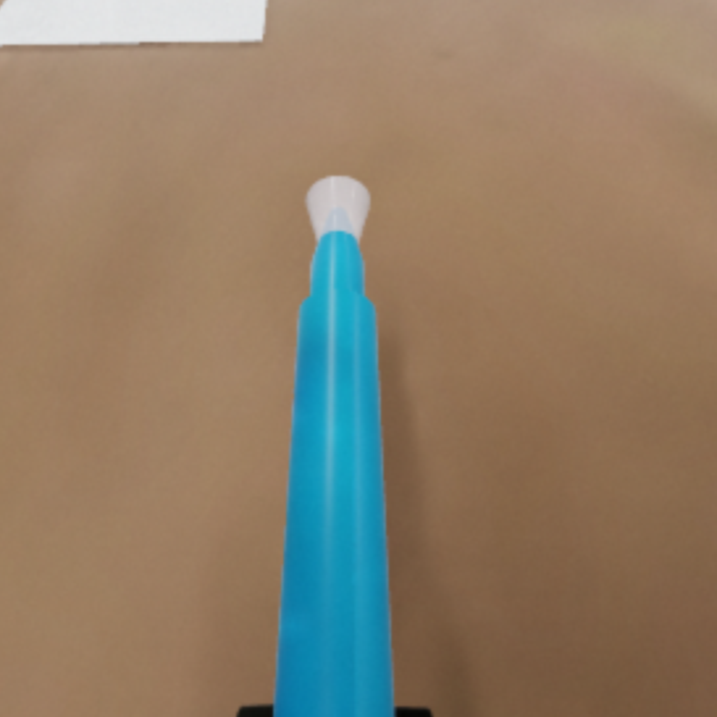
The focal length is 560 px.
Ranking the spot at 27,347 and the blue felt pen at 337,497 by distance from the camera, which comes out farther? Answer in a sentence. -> The spot at 27,347 is further away.
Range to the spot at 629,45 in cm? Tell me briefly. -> 39.5 centimetres or so.
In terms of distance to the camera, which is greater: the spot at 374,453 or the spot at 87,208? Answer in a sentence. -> The spot at 87,208 is more distant.
